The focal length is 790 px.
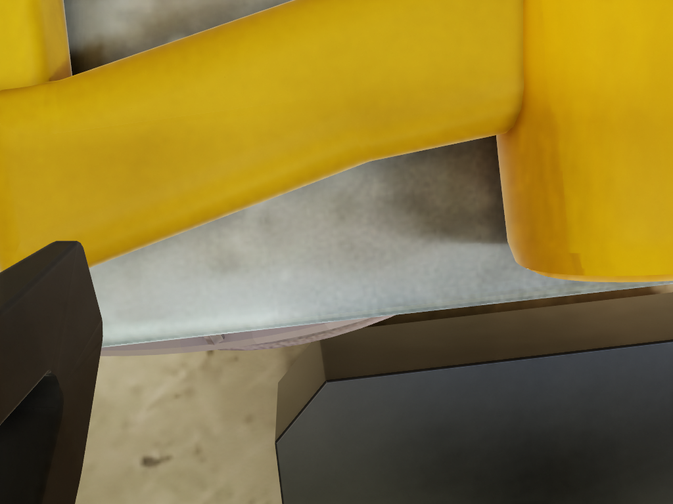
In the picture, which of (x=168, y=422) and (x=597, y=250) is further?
(x=168, y=422)

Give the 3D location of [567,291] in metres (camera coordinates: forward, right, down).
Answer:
(0.225, 0.066, 0.011)

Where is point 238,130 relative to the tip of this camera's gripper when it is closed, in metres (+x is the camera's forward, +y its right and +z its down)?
(0.082, -0.028, -0.030)

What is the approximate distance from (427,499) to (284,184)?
748 millimetres

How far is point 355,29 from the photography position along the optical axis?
16.9cm

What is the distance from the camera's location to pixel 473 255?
0.726 feet

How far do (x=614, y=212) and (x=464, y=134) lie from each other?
0.121ft

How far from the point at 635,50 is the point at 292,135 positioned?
0.07 meters

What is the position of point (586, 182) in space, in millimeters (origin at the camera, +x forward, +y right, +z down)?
(159, 51, -14)

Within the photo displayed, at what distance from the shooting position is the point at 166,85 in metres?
0.17

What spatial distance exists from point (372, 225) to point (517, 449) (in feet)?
2.30

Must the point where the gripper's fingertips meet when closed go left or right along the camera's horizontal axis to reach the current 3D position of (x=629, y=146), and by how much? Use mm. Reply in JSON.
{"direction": "right", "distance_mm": 51}

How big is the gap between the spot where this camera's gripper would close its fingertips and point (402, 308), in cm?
13.4

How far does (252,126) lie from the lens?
0.17 m

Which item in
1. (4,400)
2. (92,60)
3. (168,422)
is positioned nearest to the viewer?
(4,400)

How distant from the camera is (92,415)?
1082 mm

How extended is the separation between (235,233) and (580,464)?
0.75 m

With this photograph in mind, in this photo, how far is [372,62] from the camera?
0.555 ft

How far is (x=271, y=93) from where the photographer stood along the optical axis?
0.17 m

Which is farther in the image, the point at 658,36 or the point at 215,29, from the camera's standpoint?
the point at 215,29

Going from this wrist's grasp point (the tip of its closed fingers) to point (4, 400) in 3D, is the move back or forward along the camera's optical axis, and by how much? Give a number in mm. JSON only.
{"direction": "back", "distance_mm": 23}

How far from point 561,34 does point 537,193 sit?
0.109ft

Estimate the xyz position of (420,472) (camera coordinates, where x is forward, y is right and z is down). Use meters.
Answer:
(0.854, 0.092, 0.240)

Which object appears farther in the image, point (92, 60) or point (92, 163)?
point (92, 60)

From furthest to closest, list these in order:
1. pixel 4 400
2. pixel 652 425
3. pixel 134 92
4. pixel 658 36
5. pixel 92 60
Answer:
pixel 652 425
pixel 92 60
pixel 134 92
pixel 658 36
pixel 4 400

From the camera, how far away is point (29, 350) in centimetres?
7.2

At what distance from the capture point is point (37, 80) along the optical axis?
0.18 meters
